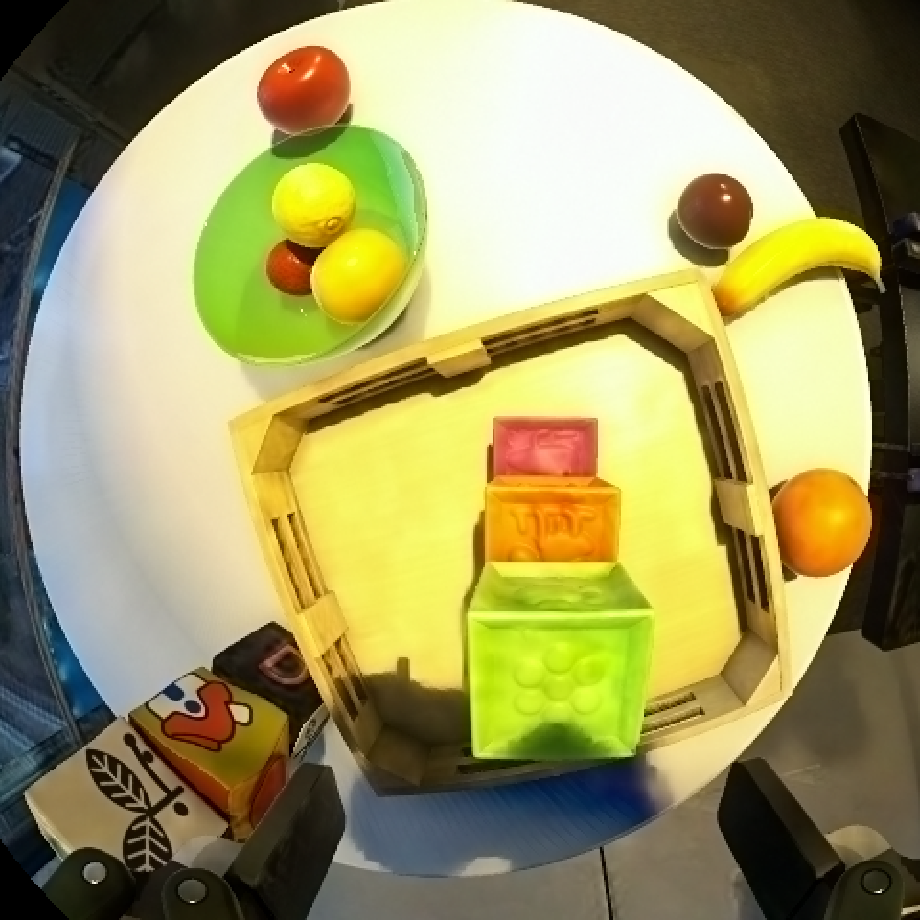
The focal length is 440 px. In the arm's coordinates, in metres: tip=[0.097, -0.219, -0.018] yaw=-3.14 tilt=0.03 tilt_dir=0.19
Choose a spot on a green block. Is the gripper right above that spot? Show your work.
Green block: at (574, 656)
Spot straight below the gripper: (534, 695)
Offset right in the image ≈ 0.011 m
Offset up in the image ≈ 0.014 m
Image right, in the arm's axes = (cos(yaw), sin(yaw)) = (cos(-3.14), sin(-3.14)) = (-1.000, -0.002)
Image up, in the arm's axes = (-sin(yaw), cos(yaw)) = (0.002, -1.000)
Move = offset right · image right + offset up · image up = 0.011 · (-1.000, -0.002) + 0.014 · (0.002, -1.000) = (-0.011, -0.014) m
New position = tip + move = (0.097, -0.219) + (-0.011, -0.014) = (0.086, -0.233) m
Length of the move = √((-0.011)² + (-0.014)²) = 0.018 m
Lined up (within 0.02 m)? 0.018 < 0.02, so yes
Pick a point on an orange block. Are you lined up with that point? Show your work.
Orange block: at (566, 508)
Spot straight below the gripper: (534, 695)
Offset right in the image ≈ 0.012 m
Offset up in the image ≈ 0.050 m
Image right, in the arm's axes = (cos(yaw), sin(yaw)) = (cos(-3.14), sin(-3.14)) = (-1.000, -0.002)
Image up, in the arm's axes = (-sin(yaw), cos(yaw)) = (0.002, -1.000)
Move = offset right · image right + offset up · image up = 0.012 · (-1.000, -0.002) + 0.050 · (0.002, -1.000) = (-0.012, -0.050) m
New position = tip + move = (0.097, -0.219) + (-0.012, -0.050) = (0.085, -0.269) m
Length of the move = √((-0.012)² + (-0.050)²) = 0.051 m
Lined up (within 0.02 m)? 0.051 ≥ 0.02, so no
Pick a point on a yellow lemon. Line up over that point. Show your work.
Yellow lemon: at (324, 200)
Spot straight below the gripper: (534, 695)
Offset right in the image ≈ -0.117 m
Offset up in the image ≈ 0.213 m
Image right, in the arm's axes = (cos(yaw), sin(yaw)) = (cos(-3.14), sin(-3.14)) = (-1.000, -0.002)
Image up, in the arm's axes = (-sin(yaw), cos(yaw)) = (0.002, -1.000)
Move = offset right · image right + offset up · image up = -0.117 · (-1.000, -0.002) + 0.213 · (0.002, -1.000) = (0.117, -0.213) m
New position = tip + move = (0.097, -0.219) + (0.117, -0.213) = (0.214, -0.432) m
Length of the move = √(0.117² + (-0.213)²) = 0.243 m
Lined up before moving (within 0.02 m)? 0.243 ≥ 0.02, so no
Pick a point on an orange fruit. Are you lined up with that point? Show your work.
Orange fruit: at (838, 512)
Spot straight below the gripper: (534, 695)
Offset right in the image ≈ 0.176 m
Offset up in the image ≈ 0.037 m
Image right, in the arm's axes = (cos(yaw), sin(yaw)) = (cos(-3.14), sin(-3.14)) = (-1.000, -0.002)
Image up, in the arm's axes = (-sin(yaw), cos(yaw)) = (0.002, -1.000)
Move = offset right · image right + offset up · image up = 0.176 · (-1.000, -0.002) + 0.037 · (0.002, -1.000) = (-0.176, -0.037) m
New position = tip + move = (0.097, -0.219) + (-0.176, -0.037) = (-0.079, -0.256) m
Length of the move = √((-0.176)² + (-0.037)²) = 0.180 m
Lined up (within 0.02 m)? 0.180 ≥ 0.02, so no
